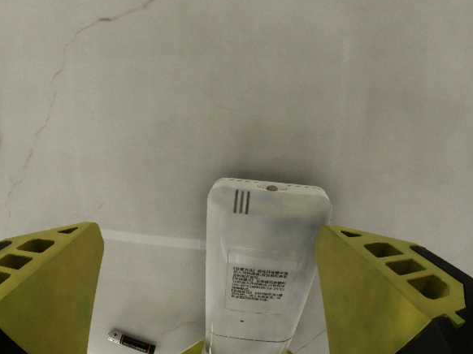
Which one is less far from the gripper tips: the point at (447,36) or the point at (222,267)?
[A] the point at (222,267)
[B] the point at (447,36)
[A]
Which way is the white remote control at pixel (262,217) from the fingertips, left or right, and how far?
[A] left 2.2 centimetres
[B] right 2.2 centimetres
[B]
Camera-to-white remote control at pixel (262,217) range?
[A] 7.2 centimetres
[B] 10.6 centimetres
[B]
